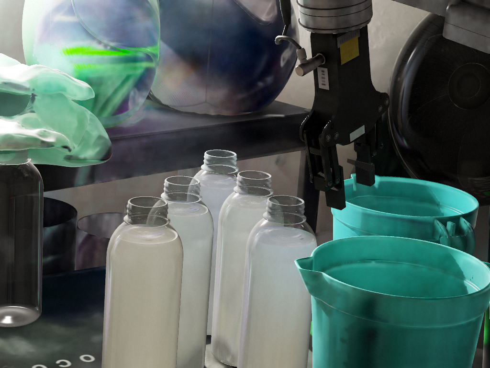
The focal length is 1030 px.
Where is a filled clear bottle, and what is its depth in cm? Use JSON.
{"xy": [150, 264], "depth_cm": 89.2}
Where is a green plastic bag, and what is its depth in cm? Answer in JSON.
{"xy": [71, 136], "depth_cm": 114.2}
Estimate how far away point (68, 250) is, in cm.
137.9
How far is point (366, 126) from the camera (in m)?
0.84
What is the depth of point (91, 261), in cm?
145.8
